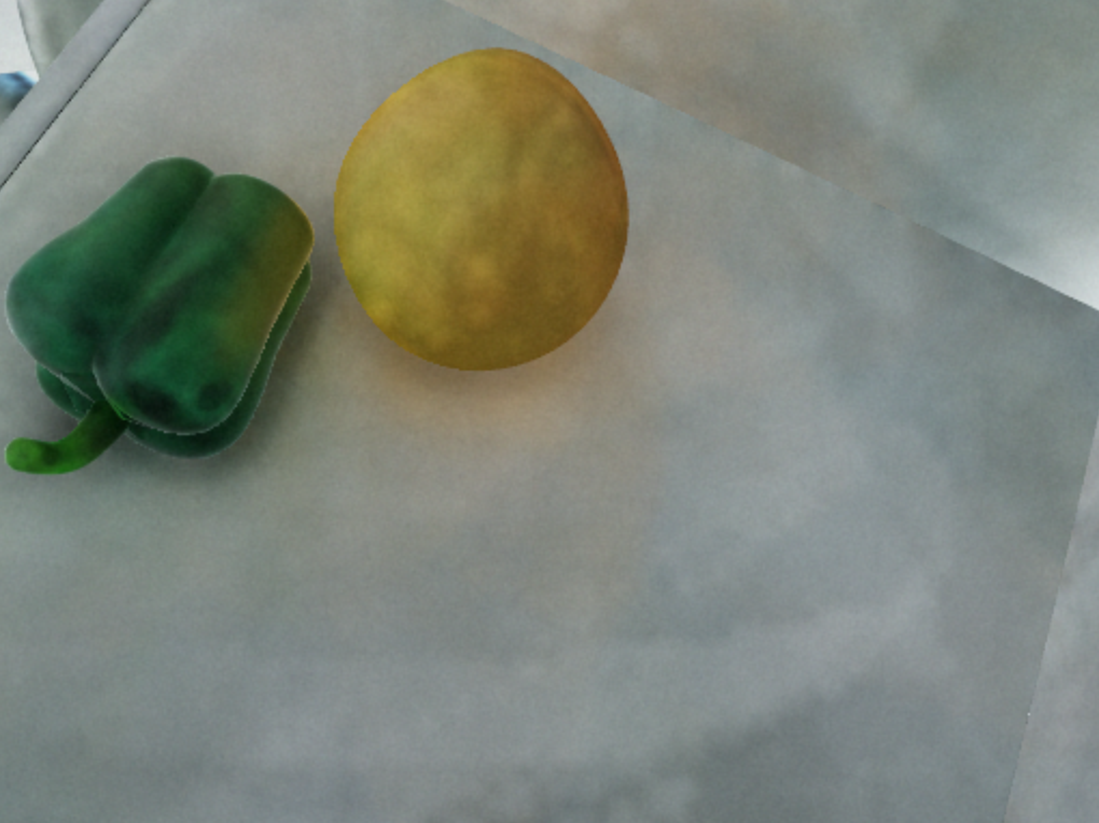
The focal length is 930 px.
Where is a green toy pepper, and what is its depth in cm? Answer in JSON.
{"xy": [169, 272], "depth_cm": 18.2}
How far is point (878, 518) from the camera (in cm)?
23.4
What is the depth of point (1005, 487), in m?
0.242
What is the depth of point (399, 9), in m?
0.260
